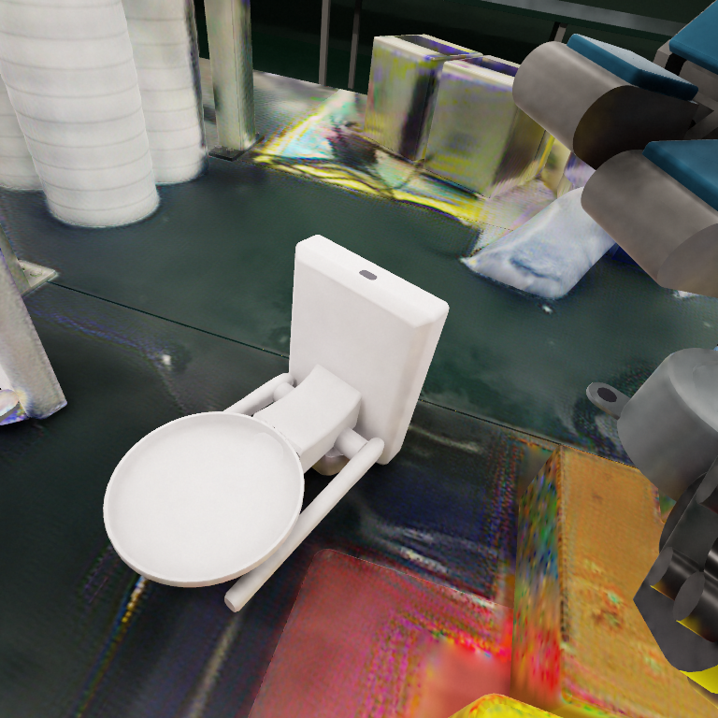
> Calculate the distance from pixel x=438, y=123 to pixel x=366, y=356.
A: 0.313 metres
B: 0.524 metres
B
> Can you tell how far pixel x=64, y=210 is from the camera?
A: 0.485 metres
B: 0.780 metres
A
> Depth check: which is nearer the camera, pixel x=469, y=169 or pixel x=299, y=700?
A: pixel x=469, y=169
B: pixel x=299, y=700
B
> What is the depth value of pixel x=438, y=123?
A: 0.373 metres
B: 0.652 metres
B
